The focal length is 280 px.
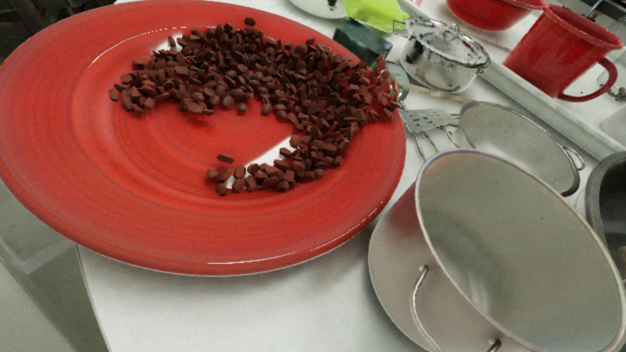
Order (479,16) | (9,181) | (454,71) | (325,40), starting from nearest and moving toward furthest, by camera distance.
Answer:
(9,181) < (325,40) < (454,71) < (479,16)

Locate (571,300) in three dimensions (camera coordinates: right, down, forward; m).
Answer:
(0.121, 0.059, 0.131)

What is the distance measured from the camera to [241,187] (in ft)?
0.56

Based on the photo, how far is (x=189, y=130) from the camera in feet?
0.62

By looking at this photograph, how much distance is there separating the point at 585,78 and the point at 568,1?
425 mm

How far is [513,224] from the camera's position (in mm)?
164

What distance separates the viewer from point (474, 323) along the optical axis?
10.0 cm

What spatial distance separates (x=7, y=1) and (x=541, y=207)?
112.6cm

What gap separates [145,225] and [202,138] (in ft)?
0.26

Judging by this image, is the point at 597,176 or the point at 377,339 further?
the point at 597,176

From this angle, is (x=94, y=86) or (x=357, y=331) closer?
(x=357, y=331)

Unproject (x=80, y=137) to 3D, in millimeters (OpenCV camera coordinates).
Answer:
(-129, -21, 152)

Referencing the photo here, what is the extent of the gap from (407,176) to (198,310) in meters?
0.17

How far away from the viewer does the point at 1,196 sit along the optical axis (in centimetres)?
79.4

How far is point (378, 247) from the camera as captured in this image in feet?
0.48

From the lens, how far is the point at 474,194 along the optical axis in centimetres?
17.1

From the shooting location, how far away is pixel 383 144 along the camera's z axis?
0.20 meters
